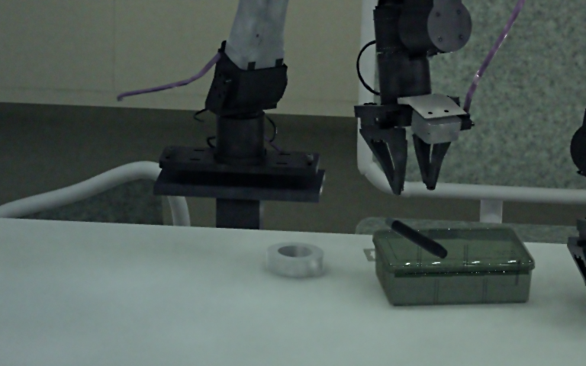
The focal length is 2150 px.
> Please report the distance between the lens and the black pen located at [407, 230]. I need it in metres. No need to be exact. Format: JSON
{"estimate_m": 2.4}
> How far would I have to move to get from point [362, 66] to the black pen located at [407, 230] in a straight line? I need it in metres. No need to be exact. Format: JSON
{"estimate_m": 1.1}
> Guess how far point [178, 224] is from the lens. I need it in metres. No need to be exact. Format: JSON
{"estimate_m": 3.1}
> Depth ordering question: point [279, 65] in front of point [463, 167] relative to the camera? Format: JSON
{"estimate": true}
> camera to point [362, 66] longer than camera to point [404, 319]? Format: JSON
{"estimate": true}
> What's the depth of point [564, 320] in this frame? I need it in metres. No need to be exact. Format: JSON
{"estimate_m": 2.3}
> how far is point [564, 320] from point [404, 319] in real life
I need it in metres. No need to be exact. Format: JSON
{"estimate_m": 0.2}
